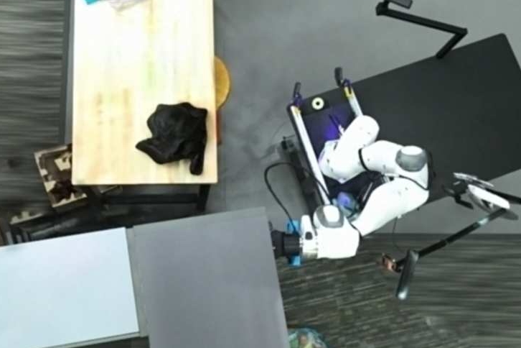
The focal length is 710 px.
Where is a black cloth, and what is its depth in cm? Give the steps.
Pixel: (181, 135)
Edge pixels: (167, 163), (185, 102)
Apparent span = √((185 - 167)² + (163 - 102)²) = 64 px
Physical span ≈ 27.6 cm
Depth = focal length · physical span / apparent span = 710 · 27.6 / 64 = 306.2 cm
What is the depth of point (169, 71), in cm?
297.9
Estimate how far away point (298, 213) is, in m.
3.871
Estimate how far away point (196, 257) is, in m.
1.968
